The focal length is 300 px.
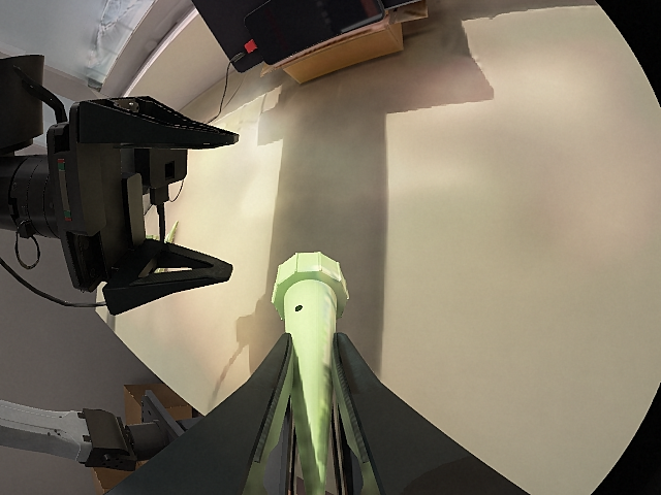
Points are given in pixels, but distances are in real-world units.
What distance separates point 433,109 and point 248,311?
27.9cm

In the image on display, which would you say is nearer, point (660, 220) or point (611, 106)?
point (660, 220)

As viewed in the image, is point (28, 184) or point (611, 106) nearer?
point (28, 184)

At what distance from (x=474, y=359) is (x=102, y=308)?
1.027m

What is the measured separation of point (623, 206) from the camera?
5.12 inches

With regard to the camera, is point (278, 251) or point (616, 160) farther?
point (278, 251)

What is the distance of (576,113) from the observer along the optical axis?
0.155m

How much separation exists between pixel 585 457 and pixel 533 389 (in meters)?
0.073

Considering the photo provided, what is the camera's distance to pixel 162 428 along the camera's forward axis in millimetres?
351

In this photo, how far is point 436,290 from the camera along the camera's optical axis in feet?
0.671

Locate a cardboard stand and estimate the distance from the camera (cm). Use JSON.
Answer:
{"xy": [314, 60], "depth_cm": 29.8}

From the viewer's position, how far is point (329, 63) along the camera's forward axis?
30.1 cm

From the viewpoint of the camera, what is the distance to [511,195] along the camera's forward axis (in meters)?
0.183

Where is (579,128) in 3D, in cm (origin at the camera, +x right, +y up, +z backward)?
(18.8, 9.0, -15.4)

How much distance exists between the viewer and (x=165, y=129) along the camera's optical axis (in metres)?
0.114

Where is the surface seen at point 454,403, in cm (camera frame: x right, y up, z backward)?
(8.8, -11.1, -17.7)

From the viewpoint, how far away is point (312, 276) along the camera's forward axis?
115 millimetres

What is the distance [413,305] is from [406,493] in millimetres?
190
